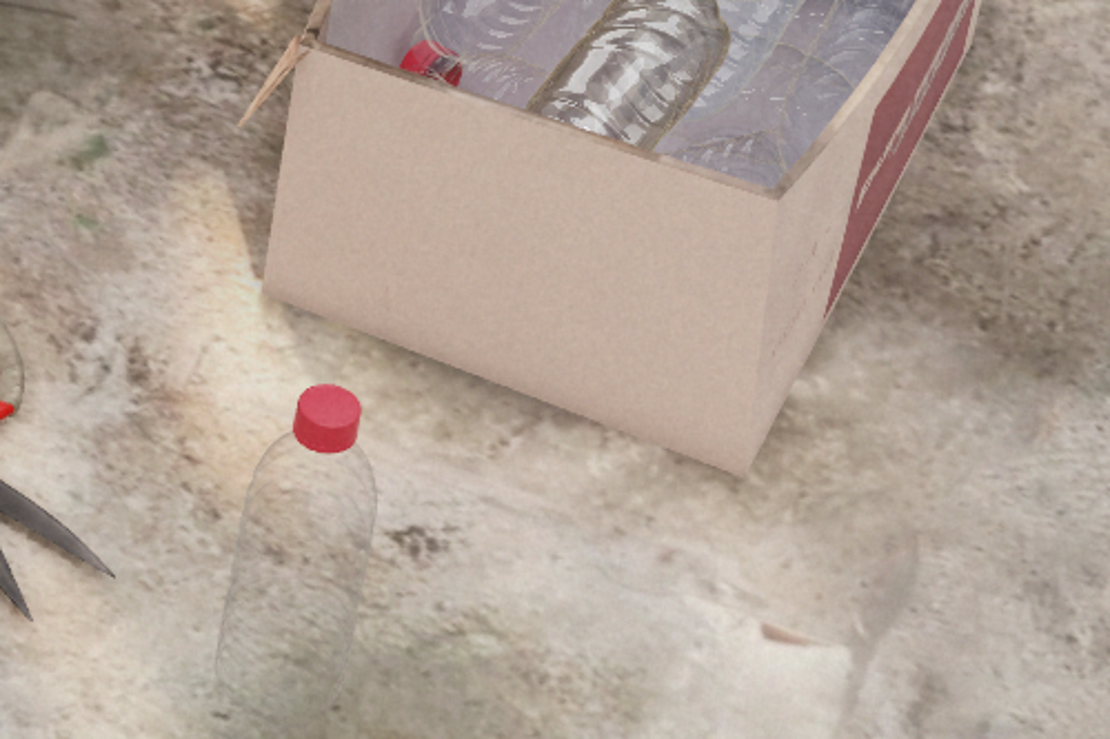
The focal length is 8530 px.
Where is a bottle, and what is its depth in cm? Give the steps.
Position in the image: (280, 571)
Edge pixels: (230, 569), (361, 594)
Span in the image = √((361 - 230)² + (594 - 569)²) = 133 px
True span ≈ 6.3 cm
Distance = focal length · true span / span in the image = 8530 · 6.3 / 133 = 404.1 cm
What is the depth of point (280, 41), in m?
4.441
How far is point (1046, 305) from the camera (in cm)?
439.1
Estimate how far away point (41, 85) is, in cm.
438.1
